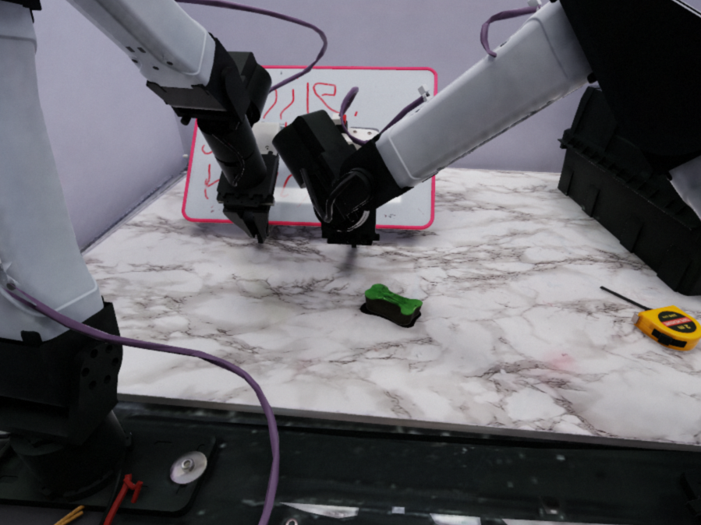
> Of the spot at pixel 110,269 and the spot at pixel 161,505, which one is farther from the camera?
The spot at pixel 110,269.
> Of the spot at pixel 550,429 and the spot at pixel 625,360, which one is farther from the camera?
The spot at pixel 625,360.
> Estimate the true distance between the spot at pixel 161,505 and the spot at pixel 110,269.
0.410 m.
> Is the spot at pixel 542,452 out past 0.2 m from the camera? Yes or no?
Yes.
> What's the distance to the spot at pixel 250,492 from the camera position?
0.343 m.
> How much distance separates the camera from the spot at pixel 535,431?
0.380 m.
